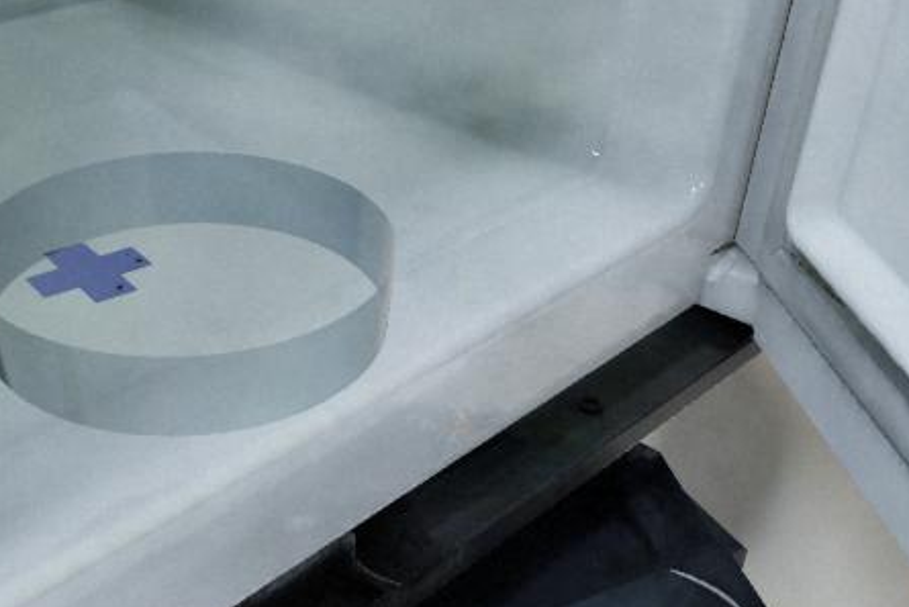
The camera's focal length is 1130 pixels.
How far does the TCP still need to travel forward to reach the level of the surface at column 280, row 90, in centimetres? That'd be 26.8 cm.
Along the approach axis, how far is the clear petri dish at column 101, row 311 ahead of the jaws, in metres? 0.136 m ahead.
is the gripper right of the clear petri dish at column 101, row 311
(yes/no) yes
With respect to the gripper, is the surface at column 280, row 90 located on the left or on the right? I'd say left.
